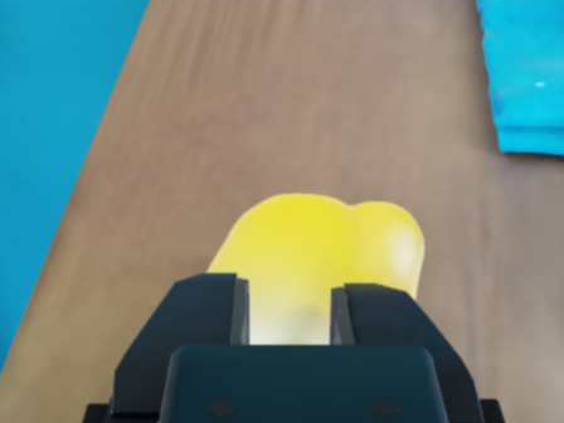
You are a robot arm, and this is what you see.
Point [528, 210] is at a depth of twenty-seven centimetres.
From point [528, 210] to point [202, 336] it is fourteen centimetres.
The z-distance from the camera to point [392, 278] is twenty centimetres.
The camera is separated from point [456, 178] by twenty-eight centimetres.
